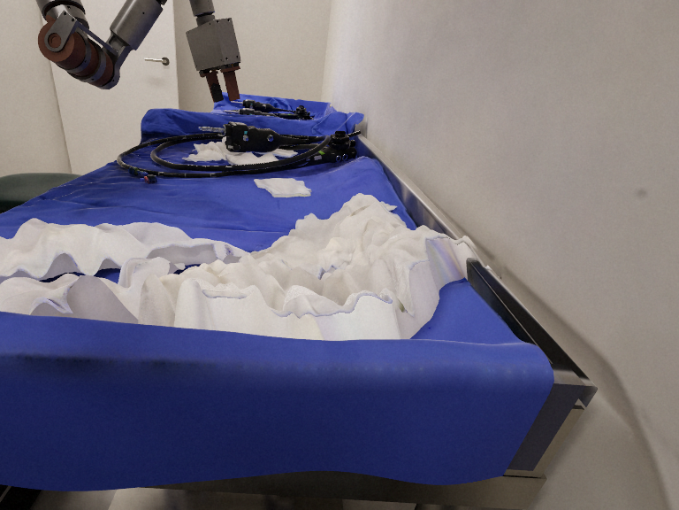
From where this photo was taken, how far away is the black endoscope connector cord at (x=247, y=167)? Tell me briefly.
Roughly 748 millimeters from the viewpoint.
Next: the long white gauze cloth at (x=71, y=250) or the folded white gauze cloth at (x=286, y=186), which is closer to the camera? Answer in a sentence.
The long white gauze cloth sits closer.
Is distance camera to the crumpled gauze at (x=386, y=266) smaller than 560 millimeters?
yes
